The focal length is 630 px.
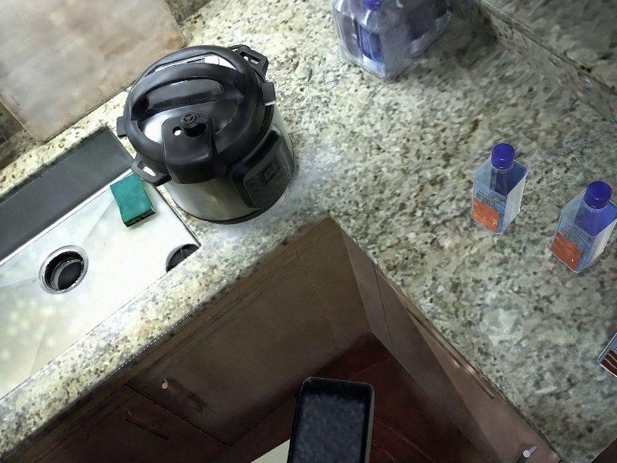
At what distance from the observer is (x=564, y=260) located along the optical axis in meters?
0.970

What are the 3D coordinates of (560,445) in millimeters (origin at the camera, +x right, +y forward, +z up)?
(345, 867, -293)

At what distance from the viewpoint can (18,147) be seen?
4.347ft

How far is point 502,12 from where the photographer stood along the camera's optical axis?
1100 millimetres

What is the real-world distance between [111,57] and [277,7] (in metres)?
0.371

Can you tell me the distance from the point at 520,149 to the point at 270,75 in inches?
20.30

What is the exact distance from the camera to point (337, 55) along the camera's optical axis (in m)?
1.281

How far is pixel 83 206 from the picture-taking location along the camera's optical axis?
1417mm

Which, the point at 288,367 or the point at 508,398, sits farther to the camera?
the point at 288,367

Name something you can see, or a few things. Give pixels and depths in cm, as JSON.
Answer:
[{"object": "cooker", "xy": [209, 110], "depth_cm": 94.7}, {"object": "bottle", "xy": [503, 190], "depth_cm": 91.3}, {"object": "cabinet door", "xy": [209, 378], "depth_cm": 134.8}, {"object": "green sponge", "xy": [132, 186], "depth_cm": 138.8}]

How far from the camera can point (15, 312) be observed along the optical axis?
1326 mm

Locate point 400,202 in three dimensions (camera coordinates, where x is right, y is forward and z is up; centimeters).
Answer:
(15.9, 109.3, 5.1)

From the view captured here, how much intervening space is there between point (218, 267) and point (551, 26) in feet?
2.280

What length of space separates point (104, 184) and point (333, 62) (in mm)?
583

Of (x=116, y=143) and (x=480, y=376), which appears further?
(x=116, y=143)

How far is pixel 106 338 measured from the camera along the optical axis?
1.074m

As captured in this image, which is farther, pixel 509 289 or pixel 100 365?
pixel 100 365

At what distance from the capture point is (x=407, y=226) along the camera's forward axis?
3.505ft
